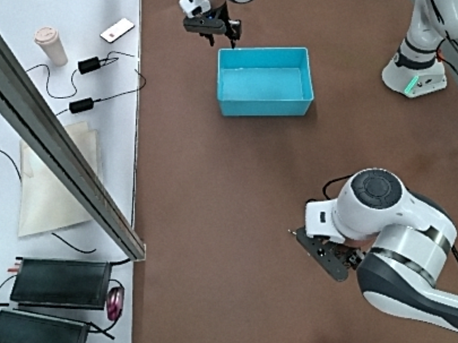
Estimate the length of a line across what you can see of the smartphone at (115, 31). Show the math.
Actual size ≈ 13.7 cm
Edge pixels: (105, 39), (130, 21)
Apparent size = √((130 - 105)² + (39 - 21)²) = 31 px
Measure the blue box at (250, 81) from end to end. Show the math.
Actual size ≈ 32.8 cm
Edge pixels: (218, 81), (310, 81)
Apparent size = 310 - 218 = 92 px
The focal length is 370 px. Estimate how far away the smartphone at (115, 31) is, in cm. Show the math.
Depth = focal length · actual size / apparent size = 370 · 13.7 / 31 = 163.5 cm
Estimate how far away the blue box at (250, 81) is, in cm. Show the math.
Depth = focal length · actual size / apparent size = 370 · 32.8 / 92 = 131.9 cm
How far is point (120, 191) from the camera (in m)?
1.207
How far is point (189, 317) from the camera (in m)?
1.004
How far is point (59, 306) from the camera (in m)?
1.032
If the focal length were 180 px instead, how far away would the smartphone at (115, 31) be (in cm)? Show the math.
Depth = focal length · actual size / apparent size = 180 · 13.7 / 31 = 79.5 cm
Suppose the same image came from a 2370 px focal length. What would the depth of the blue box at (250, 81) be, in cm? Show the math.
Depth = focal length · actual size / apparent size = 2370 · 32.8 / 92 = 845.0 cm
